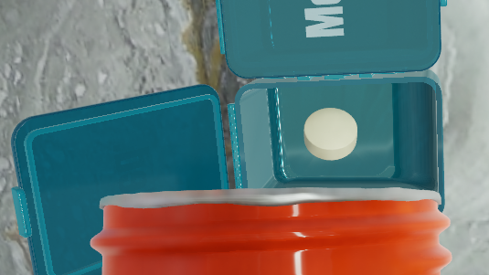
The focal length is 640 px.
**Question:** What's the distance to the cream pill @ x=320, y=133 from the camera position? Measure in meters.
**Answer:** Close to 0.129 m.

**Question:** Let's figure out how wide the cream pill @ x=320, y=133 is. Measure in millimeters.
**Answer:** The cream pill @ x=320, y=133: about 11 mm.

